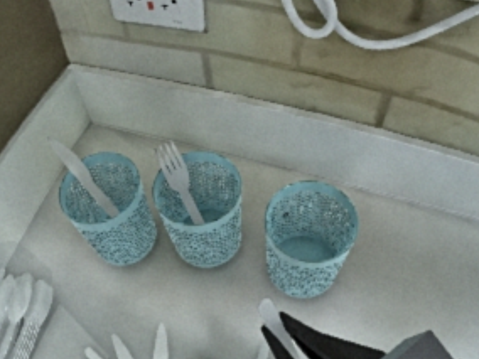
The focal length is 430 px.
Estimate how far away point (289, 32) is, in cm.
41.1
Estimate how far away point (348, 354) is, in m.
0.196
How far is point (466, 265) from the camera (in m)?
0.516
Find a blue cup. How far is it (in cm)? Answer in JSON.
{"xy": [184, 231], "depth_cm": 41.2}
